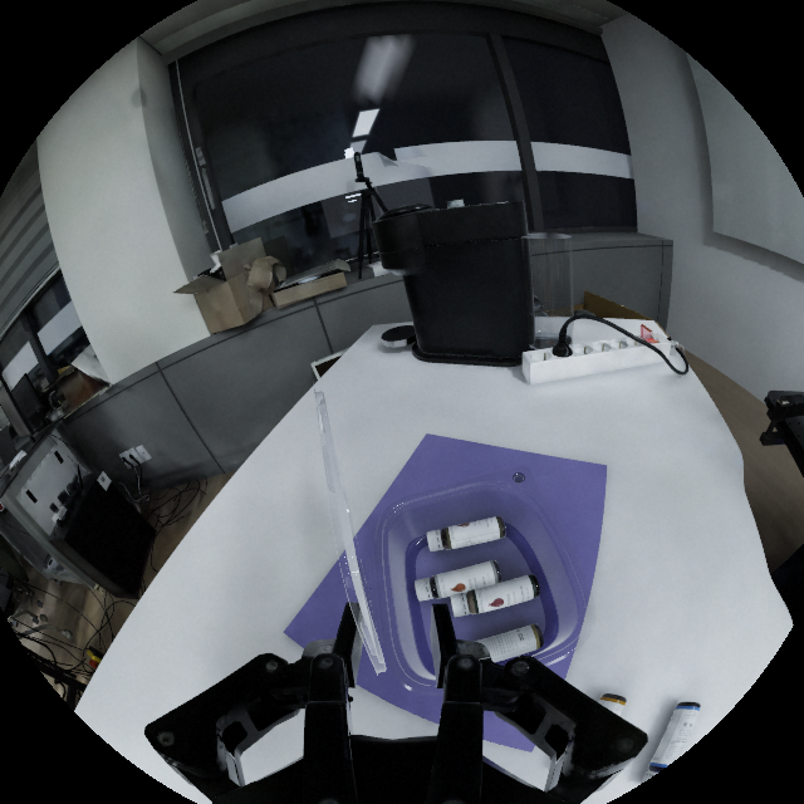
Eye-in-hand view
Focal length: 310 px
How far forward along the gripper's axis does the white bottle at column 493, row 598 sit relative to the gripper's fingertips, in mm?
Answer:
99mm in the pointing direction.
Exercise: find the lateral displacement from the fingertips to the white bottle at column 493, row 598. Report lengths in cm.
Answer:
Maybe 8.0cm to the right.
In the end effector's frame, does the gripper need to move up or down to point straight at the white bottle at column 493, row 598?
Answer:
You'd move down.
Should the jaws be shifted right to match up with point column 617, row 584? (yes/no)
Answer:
yes
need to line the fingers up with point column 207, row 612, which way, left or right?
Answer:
Left, judging by the image.
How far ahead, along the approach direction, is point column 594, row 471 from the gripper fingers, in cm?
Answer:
Estimated 20.1cm.
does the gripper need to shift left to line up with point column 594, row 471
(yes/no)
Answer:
no
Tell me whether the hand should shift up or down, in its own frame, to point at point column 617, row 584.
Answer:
For pointing at point column 617, row 584, the required vertical shift in the gripper frame is down.
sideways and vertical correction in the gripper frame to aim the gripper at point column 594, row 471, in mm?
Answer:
The gripper should go 238mm to the right and 21mm up.
